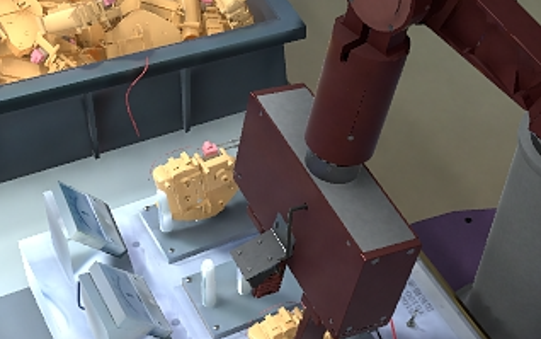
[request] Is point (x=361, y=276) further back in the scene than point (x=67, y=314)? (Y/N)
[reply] N
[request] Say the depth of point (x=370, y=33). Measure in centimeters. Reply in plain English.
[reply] The estimated depth of point (x=370, y=33) from the camera is 58.6 cm.
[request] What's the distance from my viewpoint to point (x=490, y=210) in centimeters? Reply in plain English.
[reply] The camera sees point (x=490, y=210) at a depth of 166.3 cm.
